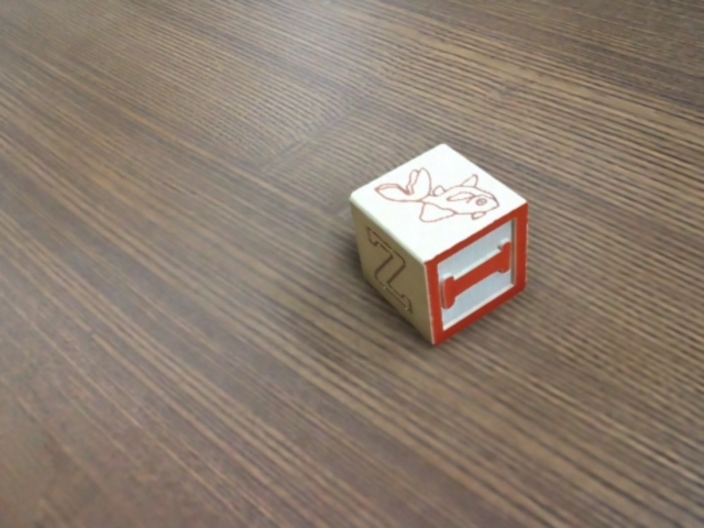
- How far back from the lens is the white block at pixel x=448, y=216, in centimetres? Digits only.
= 16.9
- Please determine how far apart point x=662, y=149 and the white block at pixel x=448, y=216 are. (Unit: centimetres) Digits only.
= 8.9
- Along the viewing direction, how far away is point x=209, y=54, in centimetres? Digits only.
= 30.0
- Give me the range from the camera to point x=562, y=238. (Unit: centimetres) Digits only.
= 20.1
